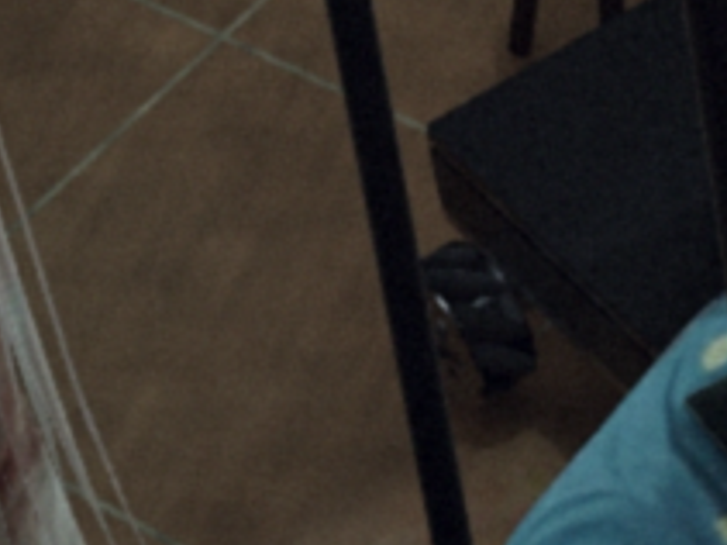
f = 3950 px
### What depth does the camera see the point at (384, 8) at?
4.47 metres

### What depth does the camera see the point at (180, 60) at?
4.47 metres

### Estimate the camera's range to the point at (677, 215).
3.79 metres

### Estimate the true distance between the point at (1, 43) and the point at (180, 60).
0.22 metres

### Please tell me the depth of the point at (1, 43) as seen from the camera.
4.54 metres

### What is the depth value of the point at (36, 60)?
4.51 metres

